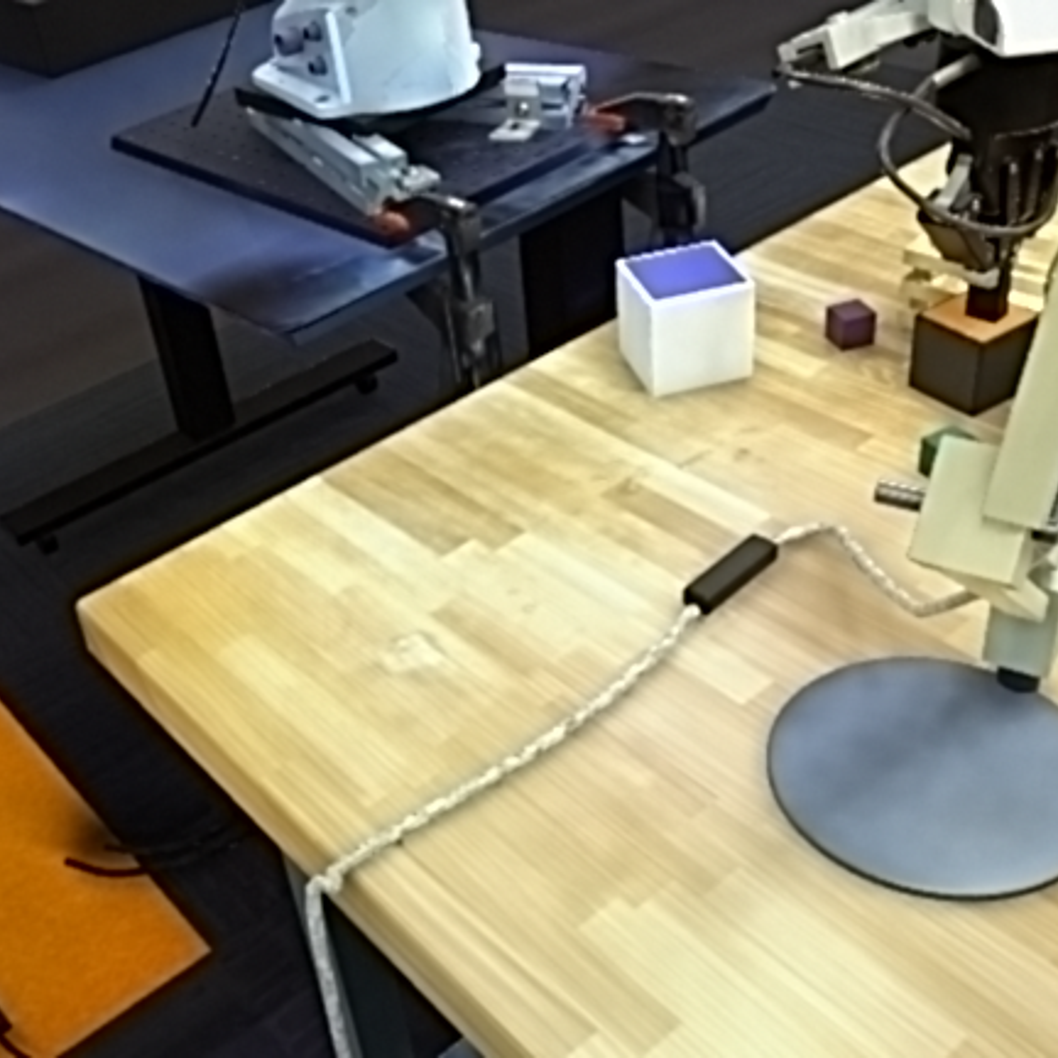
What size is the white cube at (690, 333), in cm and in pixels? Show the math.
True span: about 9.7 cm
Opposite edges: (673, 250), (701, 386)
Span in the image = sqrt((701 - 673)^2 + (386 - 250)^2) = 139 px
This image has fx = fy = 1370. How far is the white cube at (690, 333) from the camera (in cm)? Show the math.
Depth = focal length * true span / span in the image = 1370 * 9.7 / 139 = 95.6 cm
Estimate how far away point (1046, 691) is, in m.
0.669
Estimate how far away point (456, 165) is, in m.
1.203
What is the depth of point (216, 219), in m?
1.215
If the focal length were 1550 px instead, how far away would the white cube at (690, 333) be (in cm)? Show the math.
Depth = focal length * true span / span in the image = 1550 * 9.7 / 139 = 108.2 cm
